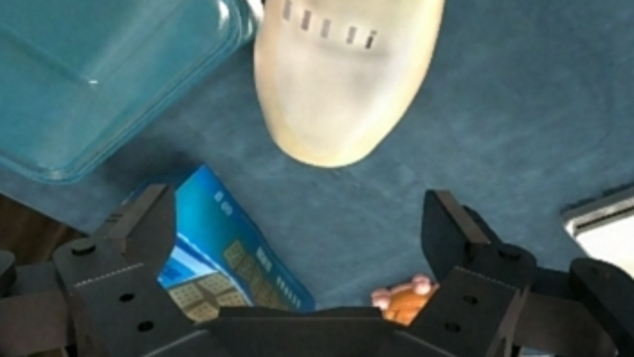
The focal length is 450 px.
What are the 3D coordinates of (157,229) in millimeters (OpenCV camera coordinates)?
(-45, 13, 133)

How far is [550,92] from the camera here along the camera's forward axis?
0.23 m

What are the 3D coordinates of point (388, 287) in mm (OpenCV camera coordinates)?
(61, 86, 397)

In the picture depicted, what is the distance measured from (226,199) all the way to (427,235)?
0.569ft

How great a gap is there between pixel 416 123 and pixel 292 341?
0.18 metres

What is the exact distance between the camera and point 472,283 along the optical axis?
0.09 m

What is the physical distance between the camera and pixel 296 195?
30.1 cm

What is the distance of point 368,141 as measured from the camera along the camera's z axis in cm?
19.4

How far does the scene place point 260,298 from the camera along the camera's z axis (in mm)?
334

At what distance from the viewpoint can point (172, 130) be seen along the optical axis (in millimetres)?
256

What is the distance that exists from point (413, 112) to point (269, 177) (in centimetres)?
10.0

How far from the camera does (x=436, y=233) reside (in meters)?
0.14

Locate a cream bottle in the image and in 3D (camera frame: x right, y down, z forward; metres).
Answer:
[310, 56], at (-0.002, -0.045, 0.160)

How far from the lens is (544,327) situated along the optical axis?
0.11 meters
